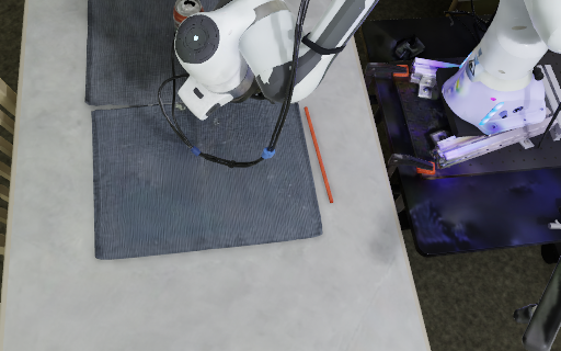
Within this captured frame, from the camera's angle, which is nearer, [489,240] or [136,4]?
[489,240]

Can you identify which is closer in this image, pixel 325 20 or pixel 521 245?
pixel 325 20

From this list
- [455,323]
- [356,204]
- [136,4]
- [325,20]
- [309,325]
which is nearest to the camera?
[325,20]

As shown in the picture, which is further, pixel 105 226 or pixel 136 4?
pixel 136 4

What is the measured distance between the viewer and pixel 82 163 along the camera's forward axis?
110.6 centimetres

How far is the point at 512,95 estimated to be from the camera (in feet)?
3.612

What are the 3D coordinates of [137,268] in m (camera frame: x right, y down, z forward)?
(-0.265, 0.171, 1.023)

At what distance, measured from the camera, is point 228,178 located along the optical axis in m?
1.118

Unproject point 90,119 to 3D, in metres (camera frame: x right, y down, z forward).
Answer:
(-0.397, -0.118, 1.153)

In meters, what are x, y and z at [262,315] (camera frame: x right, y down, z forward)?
(-0.033, 0.254, 1.006)

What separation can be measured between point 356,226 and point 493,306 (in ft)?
3.210

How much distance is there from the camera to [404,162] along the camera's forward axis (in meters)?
1.168

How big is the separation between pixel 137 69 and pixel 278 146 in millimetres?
359

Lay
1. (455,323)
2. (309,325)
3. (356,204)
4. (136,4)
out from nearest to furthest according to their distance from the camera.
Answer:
(309,325) → (356,204) → (136,4) → (455,323)

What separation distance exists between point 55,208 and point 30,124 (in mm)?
202

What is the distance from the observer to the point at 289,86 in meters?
0.760

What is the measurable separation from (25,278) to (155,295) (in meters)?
0.234

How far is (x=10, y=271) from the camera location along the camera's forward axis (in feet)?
3.280

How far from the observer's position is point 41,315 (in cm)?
97.1

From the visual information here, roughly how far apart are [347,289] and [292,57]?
481 millimetres

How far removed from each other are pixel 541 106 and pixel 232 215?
706 millimetres

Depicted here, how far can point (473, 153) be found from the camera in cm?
117.5

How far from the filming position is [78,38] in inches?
48.81
